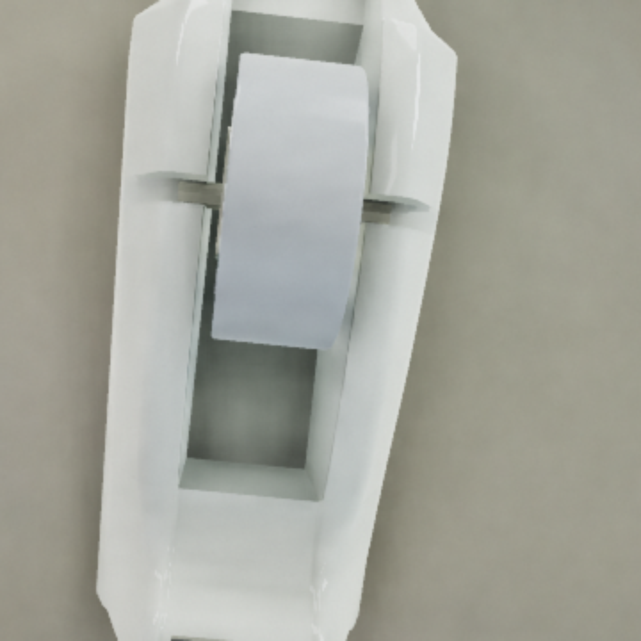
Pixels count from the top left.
Query: how long is the tape roll @ <303, 189> actually, not in the image
[cm]
Result: 4.1 centimeters
Query: I'd like to know the width of the tape roll @ <303, 189>. [cm]
Result: 1.8 centimeters
